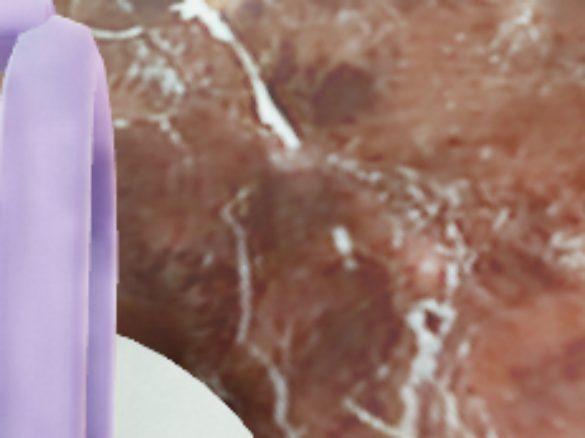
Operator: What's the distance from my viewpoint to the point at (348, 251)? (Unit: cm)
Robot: approximately 18.8 cm
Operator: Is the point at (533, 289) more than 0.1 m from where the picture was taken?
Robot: yes
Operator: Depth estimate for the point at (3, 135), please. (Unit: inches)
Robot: approximately 3.7 in
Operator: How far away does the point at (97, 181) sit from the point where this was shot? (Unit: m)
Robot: approximately 0.119 m
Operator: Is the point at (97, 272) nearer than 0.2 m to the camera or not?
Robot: yes
